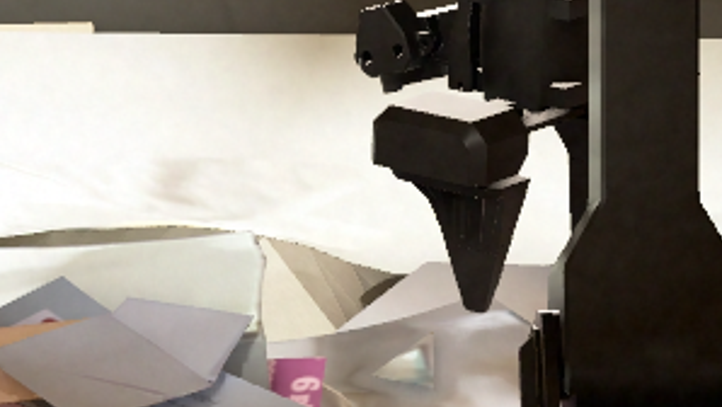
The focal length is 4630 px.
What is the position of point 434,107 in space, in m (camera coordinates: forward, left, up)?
(2.040, -0.033, 0.042)

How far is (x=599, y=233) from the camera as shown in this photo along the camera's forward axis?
5.795 feet

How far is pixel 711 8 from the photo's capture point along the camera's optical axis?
10.594 feet

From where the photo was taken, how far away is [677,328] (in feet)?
5.773

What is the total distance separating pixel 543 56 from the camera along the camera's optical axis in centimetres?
206.8

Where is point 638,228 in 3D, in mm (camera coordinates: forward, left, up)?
(1768, -106, -10)

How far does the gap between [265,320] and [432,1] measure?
0.770 metres

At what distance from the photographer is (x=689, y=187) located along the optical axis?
69.85 inches

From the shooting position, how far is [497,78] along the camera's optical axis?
2079 mm

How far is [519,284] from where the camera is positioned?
253.7 centimetres

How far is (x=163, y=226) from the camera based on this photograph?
2.395m

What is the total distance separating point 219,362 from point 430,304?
0.317 metres

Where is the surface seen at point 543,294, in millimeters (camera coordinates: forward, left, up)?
(2526, -100, -50)

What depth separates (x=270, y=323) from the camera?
2.480 meters
